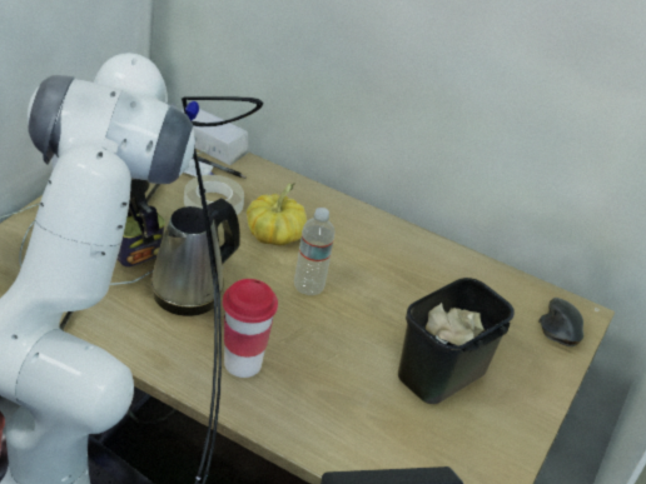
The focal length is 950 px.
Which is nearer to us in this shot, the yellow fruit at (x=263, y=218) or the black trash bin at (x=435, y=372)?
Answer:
the black trash bin
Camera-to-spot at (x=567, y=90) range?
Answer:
192cm
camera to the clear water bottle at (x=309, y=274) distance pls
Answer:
188cm
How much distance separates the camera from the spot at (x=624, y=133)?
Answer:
191cm
